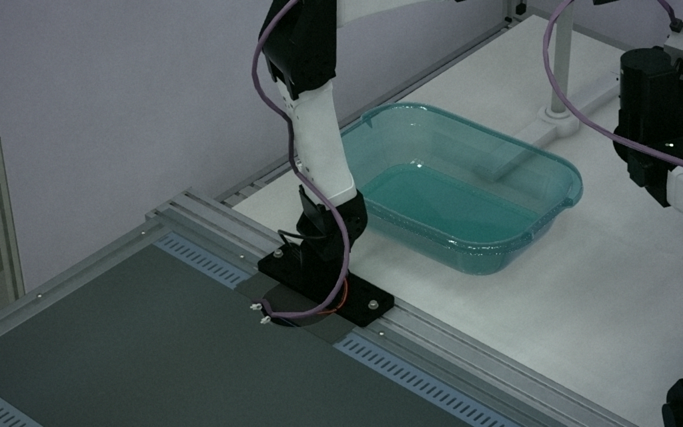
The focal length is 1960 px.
The distance between the lens and the teal clear plastic basin @ (446, 188) is 282 cm.
The point at (407, 295) lies at a distance from the teal clear plastic basin @ (446, 188) of about 25 cm.
Along the camera's viewing axis, the point at (667, 385) is 246 cm out.
The camera sees the point at (532, 341) at a depth of 254 cm.
The point at (667, 385) and the point at (277, 52) are 64 cm apart.
From where the picture was taken, the point at (277, 52) is about 240 cm away.
In camera coordinates, the point at (287, 25) has a depth of 241 cm.
